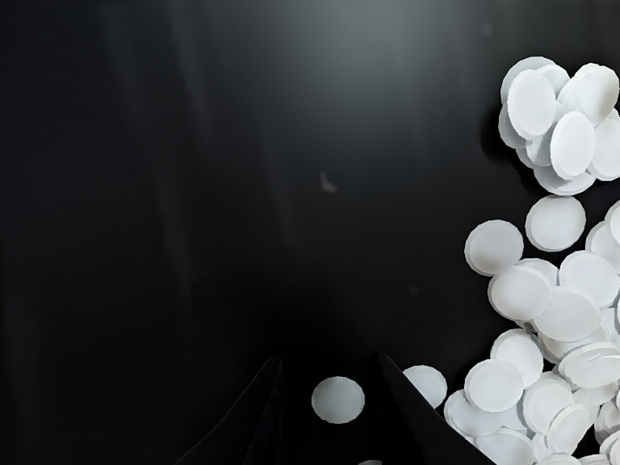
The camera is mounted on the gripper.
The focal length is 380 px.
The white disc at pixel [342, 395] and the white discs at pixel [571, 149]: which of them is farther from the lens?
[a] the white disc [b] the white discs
a

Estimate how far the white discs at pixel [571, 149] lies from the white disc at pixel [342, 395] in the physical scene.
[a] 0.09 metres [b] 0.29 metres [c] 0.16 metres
a

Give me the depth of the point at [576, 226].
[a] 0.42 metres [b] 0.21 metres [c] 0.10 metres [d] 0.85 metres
c

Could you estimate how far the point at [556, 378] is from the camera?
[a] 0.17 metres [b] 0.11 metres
b

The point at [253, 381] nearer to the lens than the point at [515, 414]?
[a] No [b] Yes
b

